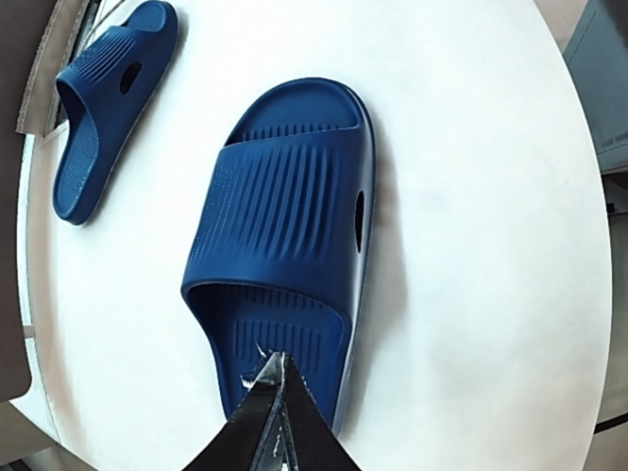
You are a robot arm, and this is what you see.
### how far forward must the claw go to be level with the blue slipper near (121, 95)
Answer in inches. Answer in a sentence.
Looking down the gripper's axis, the fingertips are behind the blue slipper near (121, 95) by 8.1 in.

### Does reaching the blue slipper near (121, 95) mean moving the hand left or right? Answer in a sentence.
From the hand's current position, the blue slipper near (121, 95) is to the left.

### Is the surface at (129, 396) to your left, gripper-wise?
yes

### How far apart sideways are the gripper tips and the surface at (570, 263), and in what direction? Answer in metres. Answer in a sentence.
The lateral offset of the surface at (570, 263) from the gripper fingertips is 0.191 m right.

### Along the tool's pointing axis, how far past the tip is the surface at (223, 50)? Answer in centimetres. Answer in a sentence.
The along-axis distance from the fingertips to the surface at (223, 50) works out to 22.4 cm.

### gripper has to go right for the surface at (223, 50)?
no

